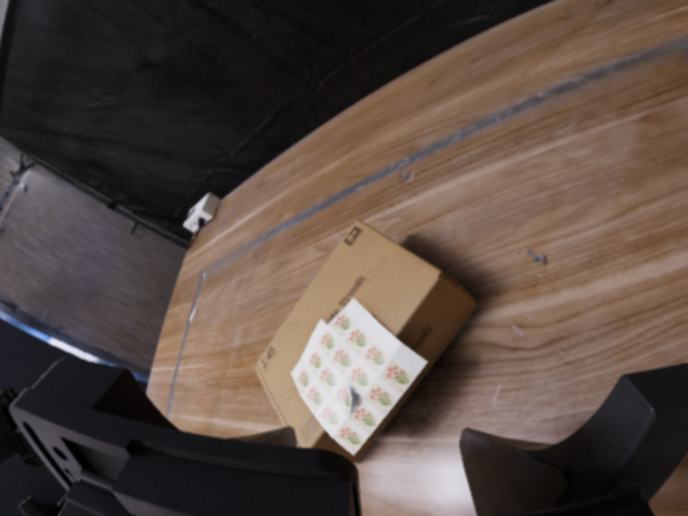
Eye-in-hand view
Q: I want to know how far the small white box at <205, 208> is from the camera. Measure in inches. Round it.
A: roughly 39 in
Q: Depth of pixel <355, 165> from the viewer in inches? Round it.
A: roughly 23 in
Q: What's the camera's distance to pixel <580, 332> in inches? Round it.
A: roughly 9 in
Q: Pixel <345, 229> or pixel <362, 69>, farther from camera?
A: pixel <362, 69>
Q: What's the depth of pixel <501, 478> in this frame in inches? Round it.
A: roughly 4 in
